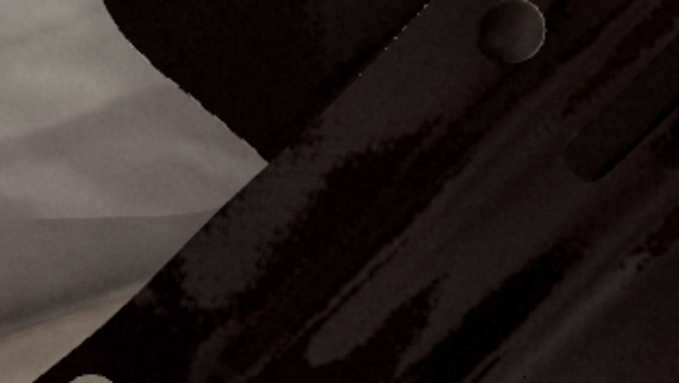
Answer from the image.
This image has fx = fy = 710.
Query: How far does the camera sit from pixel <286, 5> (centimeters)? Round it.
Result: 7 centimetres
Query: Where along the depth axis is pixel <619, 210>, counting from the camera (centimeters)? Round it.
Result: 7 centimetres
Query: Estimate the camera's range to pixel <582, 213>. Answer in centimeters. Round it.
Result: 7 centimetres
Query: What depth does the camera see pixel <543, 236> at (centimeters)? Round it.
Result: 7 centimetres
